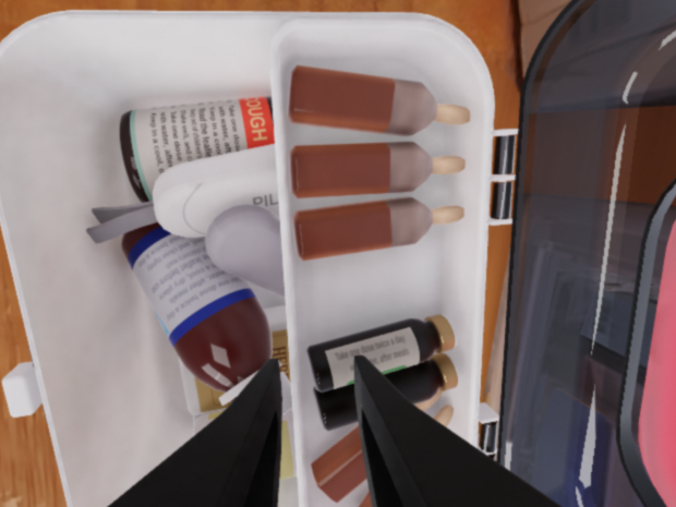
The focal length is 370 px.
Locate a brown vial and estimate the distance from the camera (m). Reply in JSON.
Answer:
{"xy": [327, 172], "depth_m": 0.121}

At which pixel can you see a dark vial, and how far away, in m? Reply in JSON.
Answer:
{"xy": [435, 334], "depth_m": 0.147}

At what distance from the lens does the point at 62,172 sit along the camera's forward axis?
12.5 centimetres

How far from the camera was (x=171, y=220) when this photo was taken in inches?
5.89

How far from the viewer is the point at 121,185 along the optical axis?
0.18 m

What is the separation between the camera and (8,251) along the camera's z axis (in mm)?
97

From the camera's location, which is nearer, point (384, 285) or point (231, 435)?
point (231, 435)

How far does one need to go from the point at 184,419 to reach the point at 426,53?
0.786 ft

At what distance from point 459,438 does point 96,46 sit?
141mm

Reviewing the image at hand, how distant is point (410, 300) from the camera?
15.8 cm

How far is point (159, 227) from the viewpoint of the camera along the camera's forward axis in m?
0.16

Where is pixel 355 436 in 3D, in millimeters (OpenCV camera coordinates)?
(6, 75, 155)

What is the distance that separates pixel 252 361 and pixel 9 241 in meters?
0.10

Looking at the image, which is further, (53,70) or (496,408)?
(496,408)

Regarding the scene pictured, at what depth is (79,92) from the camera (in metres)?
0.12

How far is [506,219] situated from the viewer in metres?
0.14

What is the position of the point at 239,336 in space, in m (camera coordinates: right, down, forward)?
(-0.044, 0.036, 0.156)

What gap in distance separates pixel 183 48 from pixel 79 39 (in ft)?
0.10
